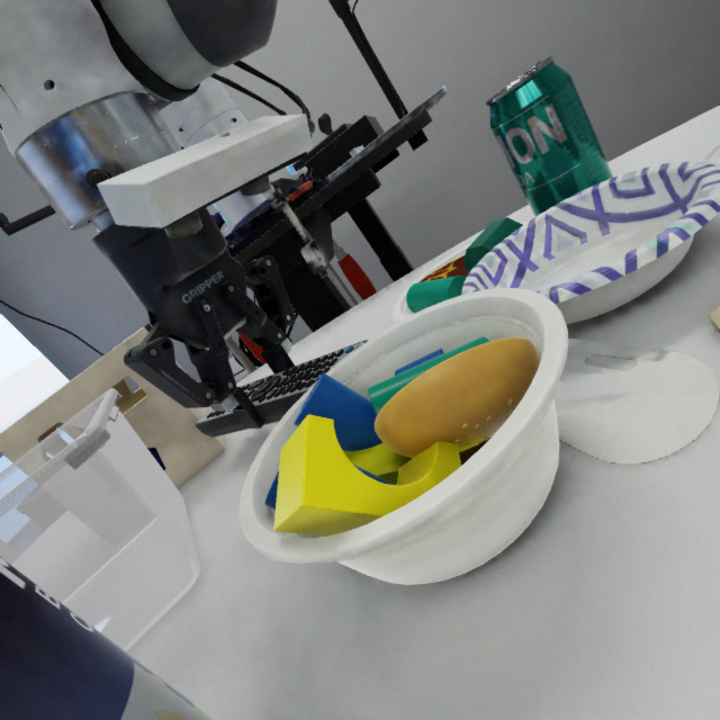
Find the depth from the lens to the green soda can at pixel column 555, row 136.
The camera is 342mm from the green soda can at pixel column 555, row 136.
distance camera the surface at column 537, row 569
Estimated at 158mm.
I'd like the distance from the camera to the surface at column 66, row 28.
The depth is 241mm.
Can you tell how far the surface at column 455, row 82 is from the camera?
Somewhere near 1766mm.
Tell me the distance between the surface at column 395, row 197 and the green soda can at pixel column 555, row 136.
1724mm
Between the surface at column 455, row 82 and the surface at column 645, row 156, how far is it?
About 1621mm apart.
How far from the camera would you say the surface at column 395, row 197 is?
1980mm or so.
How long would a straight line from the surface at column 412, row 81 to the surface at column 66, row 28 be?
It comes to 1825mm.
